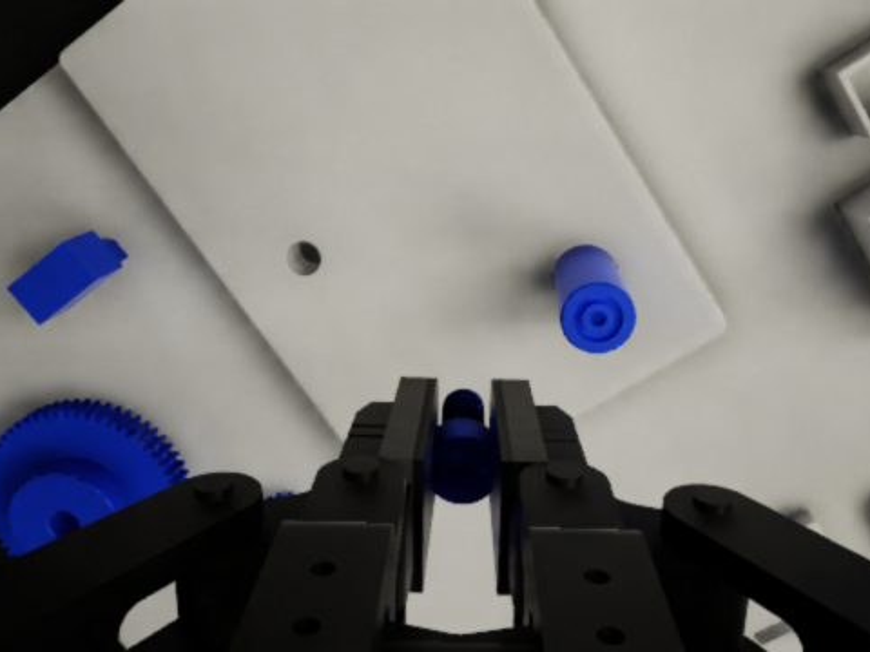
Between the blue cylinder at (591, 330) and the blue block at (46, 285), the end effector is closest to the blue cylinder.
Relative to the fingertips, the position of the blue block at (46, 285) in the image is higher.
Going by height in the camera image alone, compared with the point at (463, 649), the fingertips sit higher.
